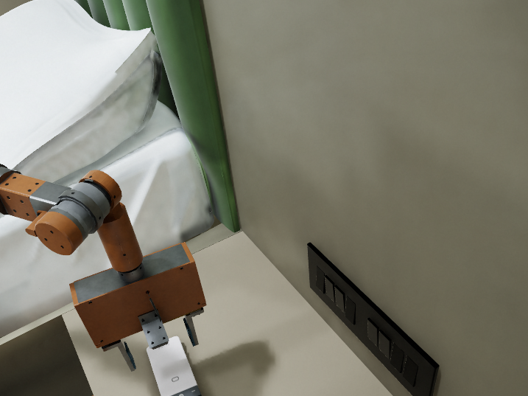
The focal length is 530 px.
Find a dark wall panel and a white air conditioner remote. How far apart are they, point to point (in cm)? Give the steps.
Dark wall panel: pixel (398, 350), depth ≈ 67.9 cm
White air conditioner remote: pixel (183, 383), depth ≈ 80.3 cm
Gap across the image ≈ 29.9 cm
Depth gap = 80.3 − 67.9 = 12.4 cm
Total distance = √(gap across the image² + depth gap²) = √(29.9² + 12.4²) = 32.4 cm
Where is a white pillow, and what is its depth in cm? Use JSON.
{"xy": [65, 113], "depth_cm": 85.7}
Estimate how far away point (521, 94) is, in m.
0.369
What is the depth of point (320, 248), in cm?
77.5
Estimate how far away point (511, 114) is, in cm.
38.3
